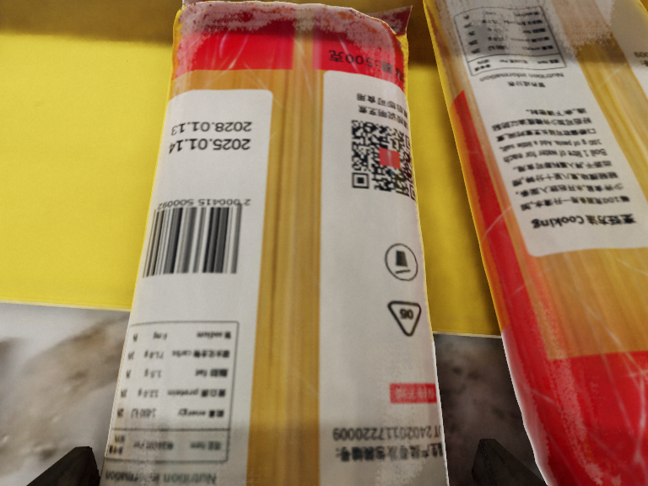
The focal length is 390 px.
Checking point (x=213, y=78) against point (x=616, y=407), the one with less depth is point (x=616, y=407).
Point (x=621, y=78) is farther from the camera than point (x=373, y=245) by 2.2 cm.
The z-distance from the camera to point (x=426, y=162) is 14.8 cm.
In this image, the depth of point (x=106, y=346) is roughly 12.3 cm.
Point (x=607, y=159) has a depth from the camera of 11.2 cm.
